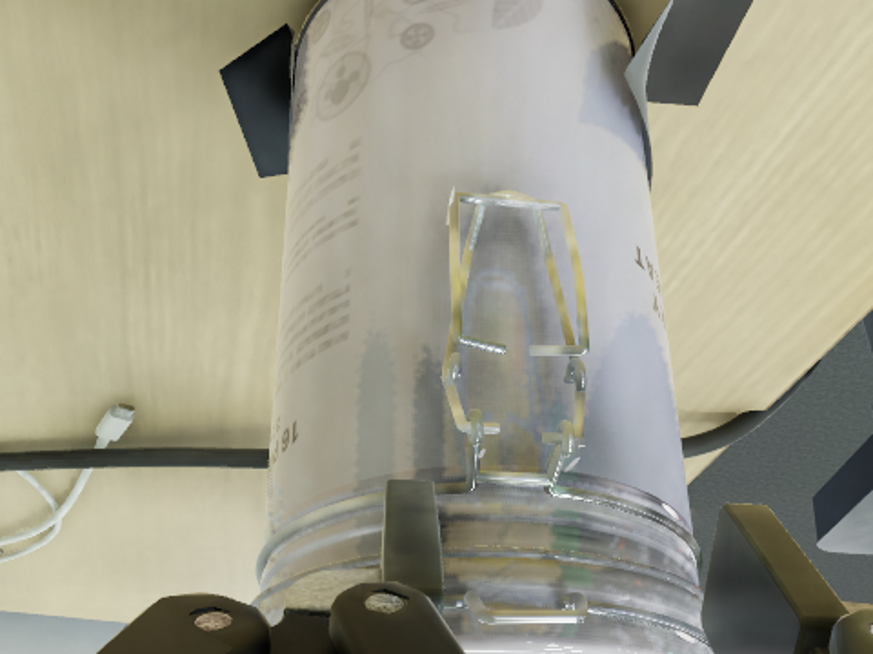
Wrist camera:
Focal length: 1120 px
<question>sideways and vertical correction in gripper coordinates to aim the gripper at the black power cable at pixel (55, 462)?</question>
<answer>Left: 7.1 inches, down: 4.3 inches</answer>
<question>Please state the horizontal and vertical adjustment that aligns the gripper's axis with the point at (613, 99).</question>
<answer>Right: 0.9 inches, up: 2.4 inches</answer>
